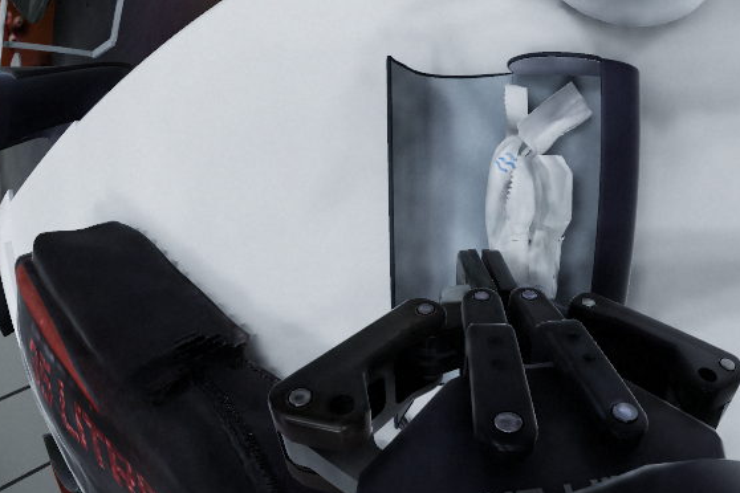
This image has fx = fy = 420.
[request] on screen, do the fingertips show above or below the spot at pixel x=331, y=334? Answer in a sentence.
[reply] In the photo, the fingertips are above the spot at pixel x=331, y=334.
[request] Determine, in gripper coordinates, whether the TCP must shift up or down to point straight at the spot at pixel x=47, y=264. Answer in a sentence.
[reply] Go down.
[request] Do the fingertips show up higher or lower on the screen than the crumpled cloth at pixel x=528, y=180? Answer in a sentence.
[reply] The fingertips are lower in the shot.
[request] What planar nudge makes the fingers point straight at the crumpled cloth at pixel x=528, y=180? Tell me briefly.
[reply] 23 millimetres right and 35 millimetres up, roughly.
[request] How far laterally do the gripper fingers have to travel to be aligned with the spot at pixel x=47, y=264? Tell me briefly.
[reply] Probably 344 millimetres left.
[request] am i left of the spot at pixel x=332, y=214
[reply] No
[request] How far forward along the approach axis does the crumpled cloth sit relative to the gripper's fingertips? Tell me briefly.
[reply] 15 millimetres.
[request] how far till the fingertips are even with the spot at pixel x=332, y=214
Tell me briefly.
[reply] Approx. 82 millimetres.
